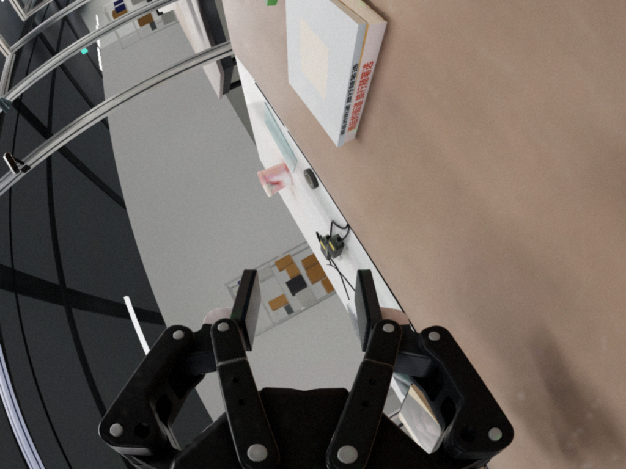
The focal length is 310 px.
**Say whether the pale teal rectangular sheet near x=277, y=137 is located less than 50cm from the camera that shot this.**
No.

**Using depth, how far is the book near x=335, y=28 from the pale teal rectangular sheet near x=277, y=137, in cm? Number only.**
70.7

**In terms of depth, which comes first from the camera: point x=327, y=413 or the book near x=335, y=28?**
point x=327, y=413

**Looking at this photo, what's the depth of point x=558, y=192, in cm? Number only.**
18.9

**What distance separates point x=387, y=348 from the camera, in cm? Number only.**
10.9

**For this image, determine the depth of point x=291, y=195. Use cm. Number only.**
129.2

